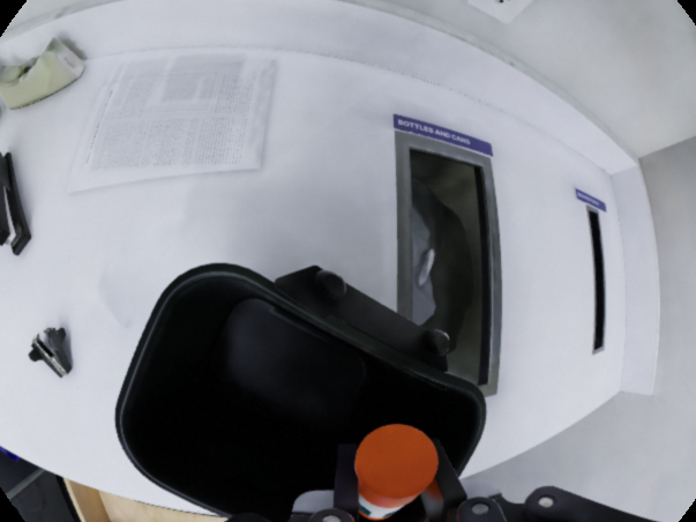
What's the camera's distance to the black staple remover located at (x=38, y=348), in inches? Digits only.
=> 6.8
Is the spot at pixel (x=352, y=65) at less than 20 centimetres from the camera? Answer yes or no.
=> No
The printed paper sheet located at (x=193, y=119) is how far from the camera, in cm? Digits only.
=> 27.3
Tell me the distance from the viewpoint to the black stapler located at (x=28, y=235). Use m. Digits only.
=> 0.191
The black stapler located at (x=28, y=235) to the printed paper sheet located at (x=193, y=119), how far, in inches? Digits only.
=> 10.2
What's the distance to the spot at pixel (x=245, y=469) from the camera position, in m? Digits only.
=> 0.142
